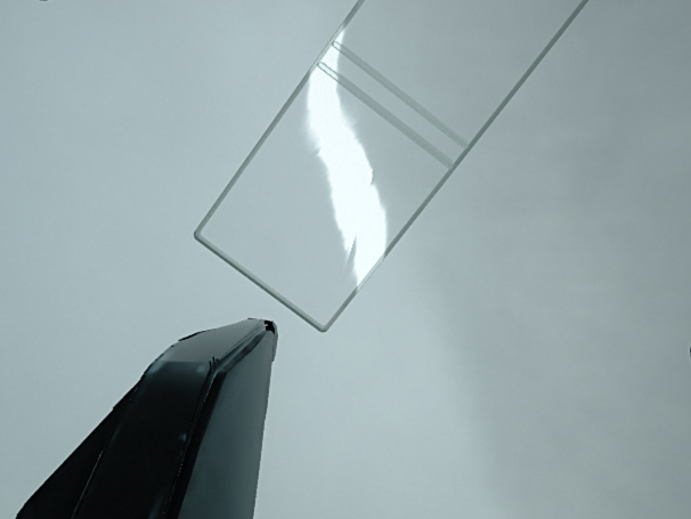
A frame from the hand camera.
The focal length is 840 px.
Input: The surface at (x=133, y=234) is how far from the surface at (x=598, y=186)? In cm, please.
Output: My estimate is 11.4 centimeters.
Input: The surface at (x=138, y=459) and the surface at (x=133, y=234): which one is nearer to the camera?
Output: Closer: the surface at (x=138, y=459)
Input: Let me know the depth of the long clear divider at (x=351, y=200). In cm, please.
Output: About 19.7 centimeters.
Input: The surface at (x=598, y=186) is how far from the camera? In cm, please.
Output: Estimated at 19.4 centimeters.
Input: Depth reading at the surface at (x=83, y=307)? In cm, please.
Output: Around 21.8 centimeters.
Input: The surface at (x=588, y=379): more than 9 centimeters from the lens or not? Answer yes or no.
Output: yes
Input: Tell me the distance from the camera to the surface at (x=639, y=225). In cm, please.
Output: That's 19.5 centimeters.
